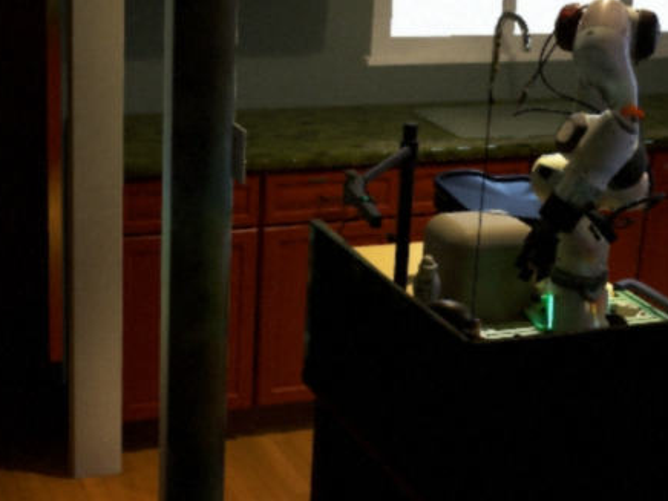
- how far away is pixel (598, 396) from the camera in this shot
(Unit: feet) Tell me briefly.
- Roughly 7.9 feet.
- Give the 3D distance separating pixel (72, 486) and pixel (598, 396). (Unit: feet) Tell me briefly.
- Around 7.7 feet.
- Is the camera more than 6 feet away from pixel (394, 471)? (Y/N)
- Y
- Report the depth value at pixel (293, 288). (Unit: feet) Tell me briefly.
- Somewhere near 15.1 feet.
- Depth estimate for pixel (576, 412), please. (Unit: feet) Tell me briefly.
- Looks like 7.8 feet.
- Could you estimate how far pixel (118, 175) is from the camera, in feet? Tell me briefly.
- About 13.7 feet.
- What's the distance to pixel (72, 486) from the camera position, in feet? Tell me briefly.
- Estimated at 14.4 feet.
